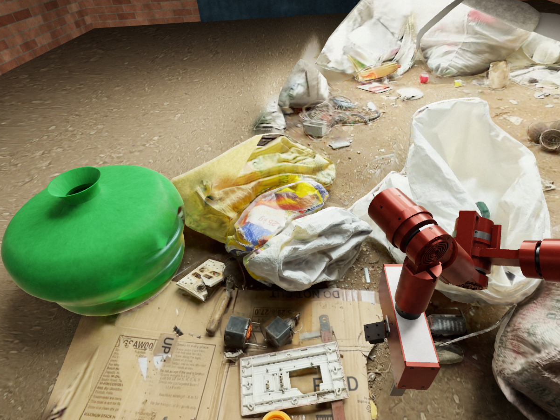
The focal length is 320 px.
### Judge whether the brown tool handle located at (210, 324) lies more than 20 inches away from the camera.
yes

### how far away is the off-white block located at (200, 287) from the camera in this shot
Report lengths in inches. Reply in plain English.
The off-white block located at (200, 287) has a depth from the camera of 36.5 inches.

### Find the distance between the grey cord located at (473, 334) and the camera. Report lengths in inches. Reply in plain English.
Looking through the camera, the grey cord located at (473, 334) is about 27.5 inches away.

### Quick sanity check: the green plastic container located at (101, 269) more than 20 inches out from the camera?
yes

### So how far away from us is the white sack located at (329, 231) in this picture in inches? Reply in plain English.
The white sack located at (329, 231) sits 34.8 inches from the camera.

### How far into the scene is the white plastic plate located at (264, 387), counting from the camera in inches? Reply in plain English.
From where the picture was taken, the white plastic plate located at (264, 387) is about 29.3 inches away.

